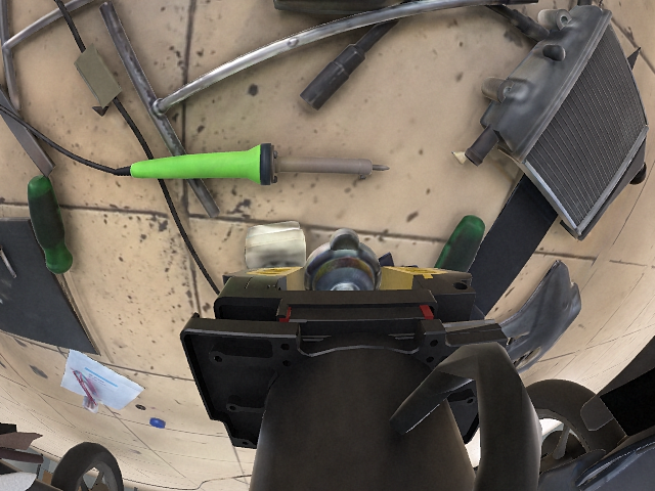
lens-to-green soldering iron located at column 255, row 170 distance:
19.1 centimeters
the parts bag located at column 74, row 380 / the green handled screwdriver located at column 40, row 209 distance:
42.9 centimeters
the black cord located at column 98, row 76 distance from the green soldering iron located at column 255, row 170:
14.4 centimeters
